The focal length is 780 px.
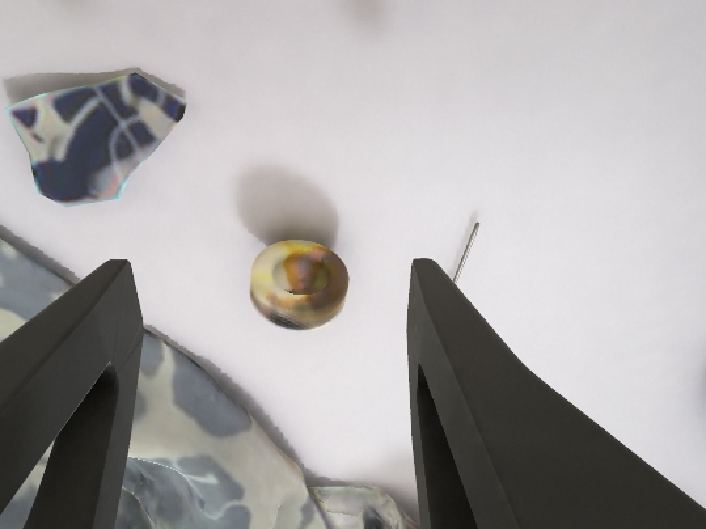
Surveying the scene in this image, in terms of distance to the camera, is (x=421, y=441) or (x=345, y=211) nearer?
(x=421, y=441)

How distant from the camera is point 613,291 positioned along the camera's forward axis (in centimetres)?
15.6

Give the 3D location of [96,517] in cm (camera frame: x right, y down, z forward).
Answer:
(-3.2, 3.1, 9.6)

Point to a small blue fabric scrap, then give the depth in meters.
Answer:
(55, 130), 0.129 meters

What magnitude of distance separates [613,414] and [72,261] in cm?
12.7

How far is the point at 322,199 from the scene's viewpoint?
14.2cm

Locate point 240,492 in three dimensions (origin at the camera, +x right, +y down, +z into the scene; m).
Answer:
(-0.027, 0.054, 0.187)

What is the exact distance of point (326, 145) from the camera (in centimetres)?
13.3

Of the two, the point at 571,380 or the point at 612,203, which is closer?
the point at 612,203

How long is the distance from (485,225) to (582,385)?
5.6cm

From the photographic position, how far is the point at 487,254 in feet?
0.493

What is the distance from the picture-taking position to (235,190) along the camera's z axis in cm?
14.1

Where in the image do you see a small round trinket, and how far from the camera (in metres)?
[287, 288], 0.142 metres

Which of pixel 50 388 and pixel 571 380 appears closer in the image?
pixel 50 388

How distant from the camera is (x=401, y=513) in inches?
8.60

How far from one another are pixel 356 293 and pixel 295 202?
0.027m

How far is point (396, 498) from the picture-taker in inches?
8.77

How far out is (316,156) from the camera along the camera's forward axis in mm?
135

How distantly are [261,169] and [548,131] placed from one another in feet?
0.161
